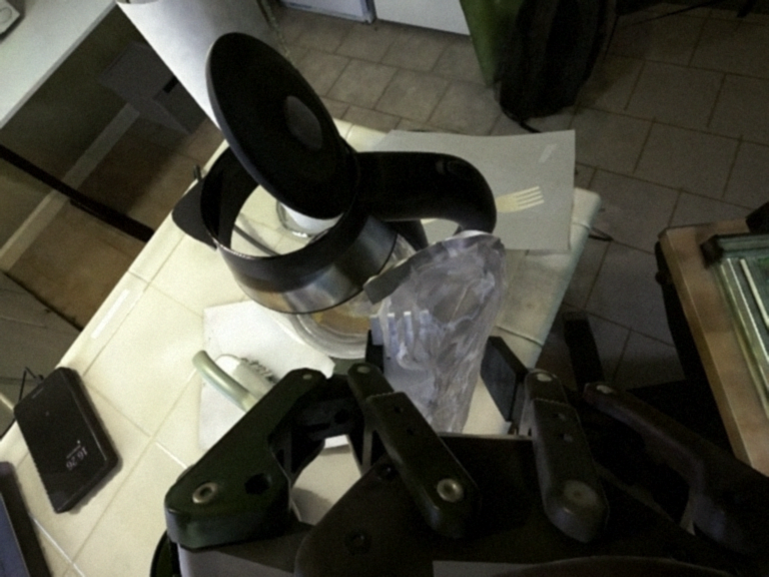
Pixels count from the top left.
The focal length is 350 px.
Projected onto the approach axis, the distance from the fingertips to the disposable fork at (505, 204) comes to 0.291 metres.
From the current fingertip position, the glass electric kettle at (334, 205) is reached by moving 0.049 metres to the left, 0.067 metres up and 0.036 metres forward.
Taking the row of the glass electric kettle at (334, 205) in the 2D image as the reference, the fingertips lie below it.
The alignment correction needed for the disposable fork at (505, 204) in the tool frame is 0.132 metres to the right and 0.057 metres up.
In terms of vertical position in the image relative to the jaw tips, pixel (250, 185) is further up.
